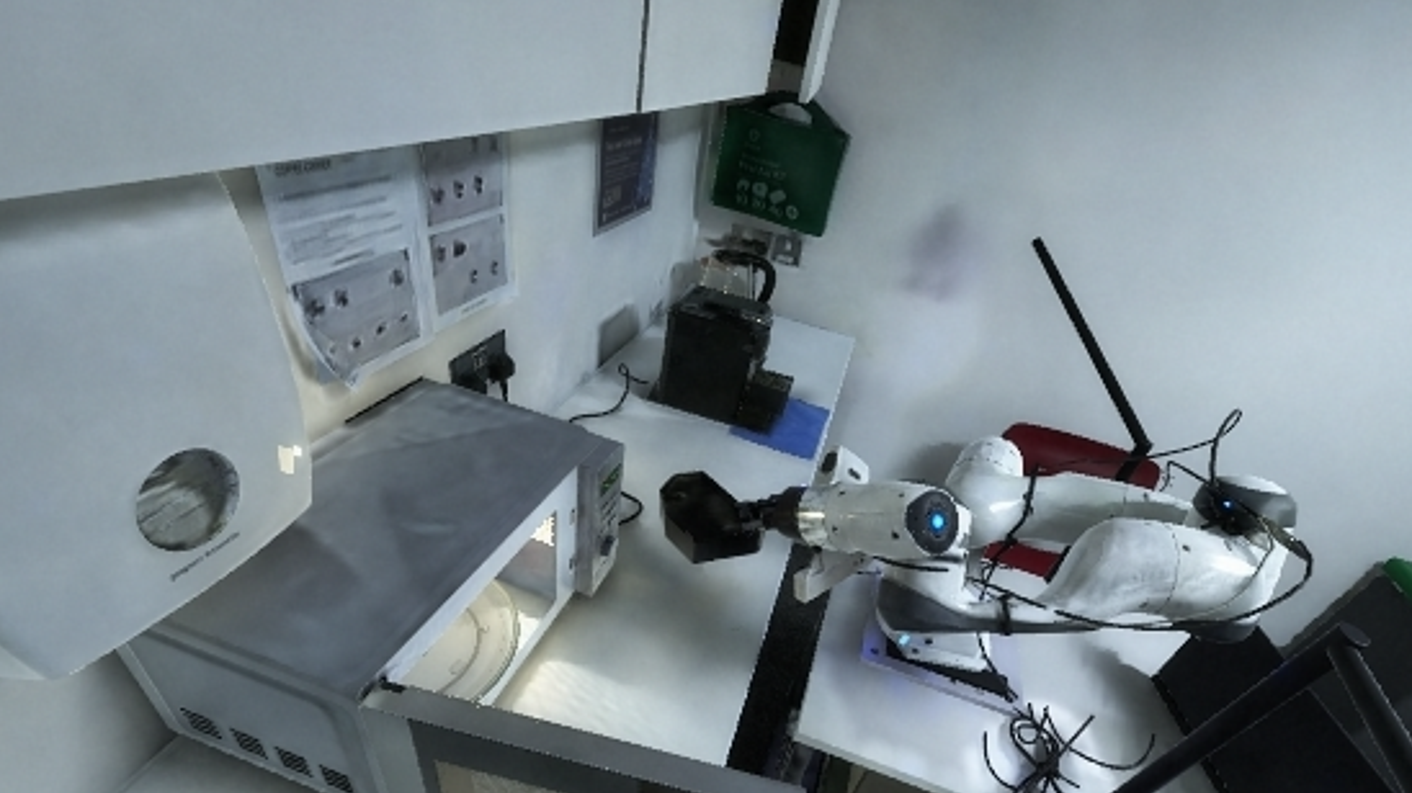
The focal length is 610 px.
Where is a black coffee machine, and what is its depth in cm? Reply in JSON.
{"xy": [696, 366], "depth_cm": 132.3}
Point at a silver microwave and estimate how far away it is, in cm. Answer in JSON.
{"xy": [421, 469], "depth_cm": 69.9}
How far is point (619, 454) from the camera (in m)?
0.824
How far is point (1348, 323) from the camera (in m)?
1.619
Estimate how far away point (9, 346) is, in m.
0.329
